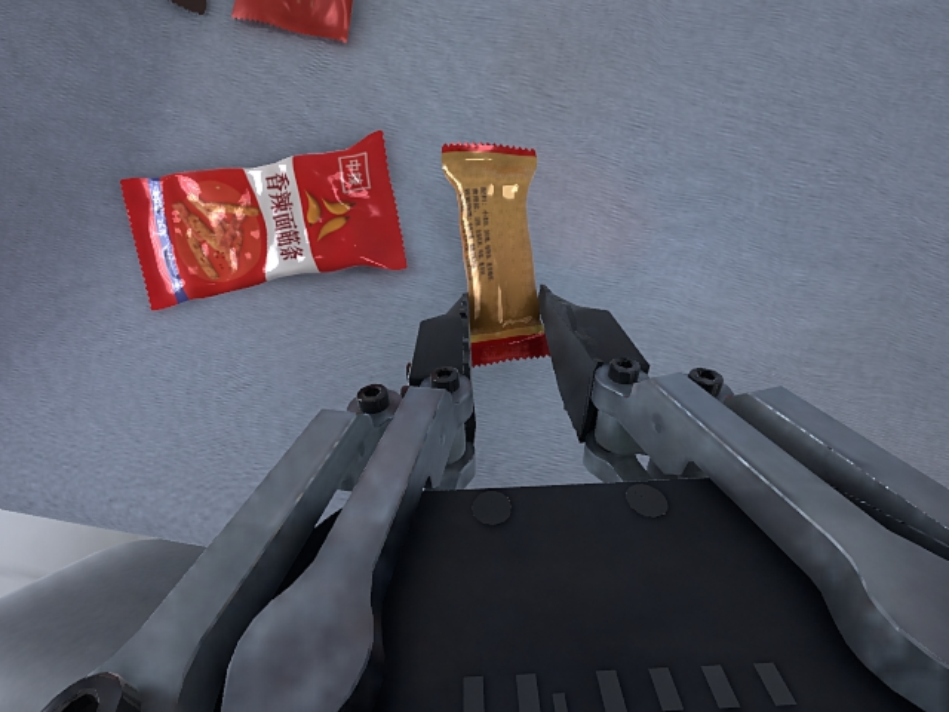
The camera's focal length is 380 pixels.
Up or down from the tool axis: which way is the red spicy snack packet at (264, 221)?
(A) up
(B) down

(A) up

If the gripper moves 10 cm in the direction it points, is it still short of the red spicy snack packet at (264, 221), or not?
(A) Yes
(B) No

(B) No

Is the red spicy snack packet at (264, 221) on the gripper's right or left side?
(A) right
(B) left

(B) left

